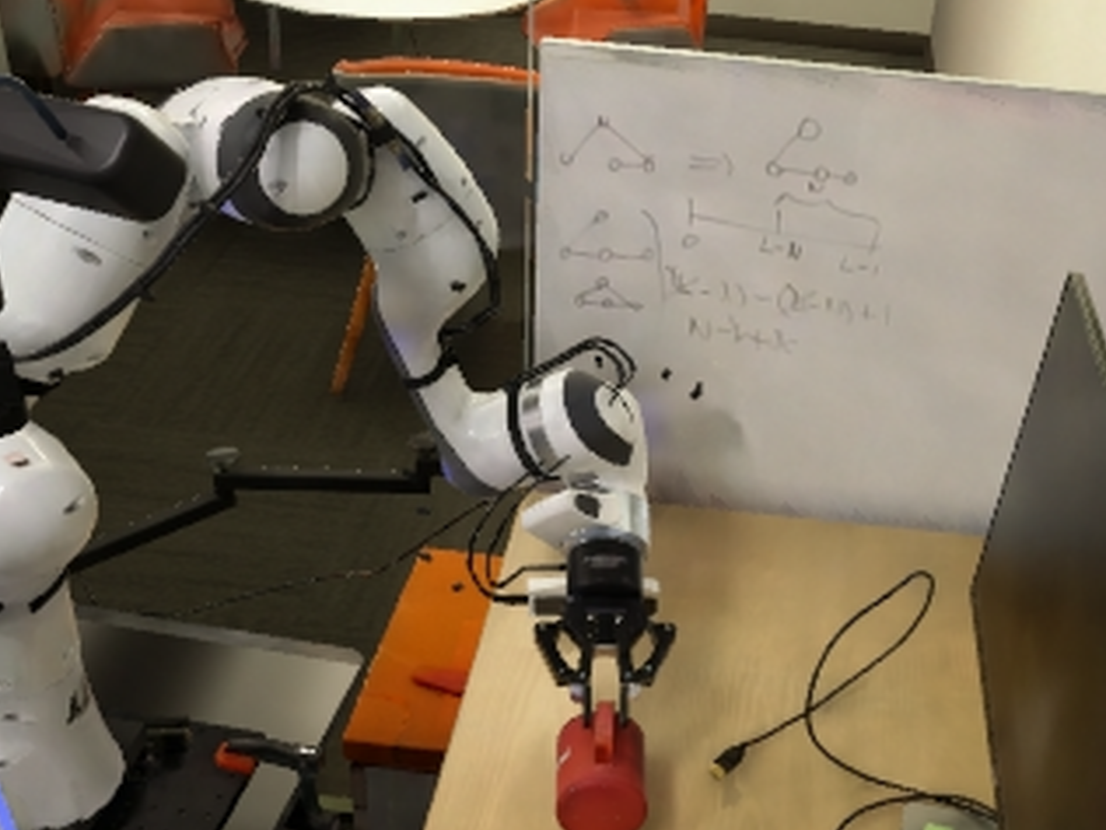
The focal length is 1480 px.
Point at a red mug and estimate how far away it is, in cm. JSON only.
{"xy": [607, 768], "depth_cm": 132.3}
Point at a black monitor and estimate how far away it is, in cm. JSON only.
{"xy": [1090, 635], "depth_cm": 102.3}
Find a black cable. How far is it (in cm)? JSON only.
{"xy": [722, 761], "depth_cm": 144.5}
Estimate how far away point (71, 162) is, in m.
0.519
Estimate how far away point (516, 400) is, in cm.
138.9
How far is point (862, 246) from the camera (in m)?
1.673
